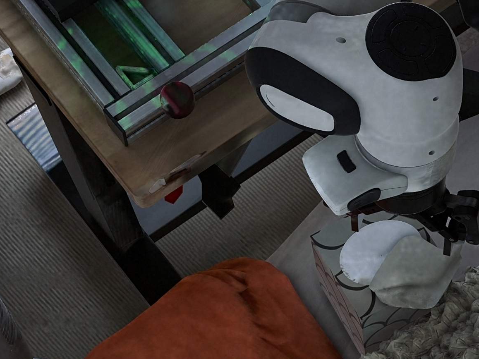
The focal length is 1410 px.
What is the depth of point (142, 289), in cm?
224.0
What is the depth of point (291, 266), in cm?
165.2
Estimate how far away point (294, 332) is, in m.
1.584
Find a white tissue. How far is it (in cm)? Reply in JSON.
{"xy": [414, 272], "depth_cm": 144.2}
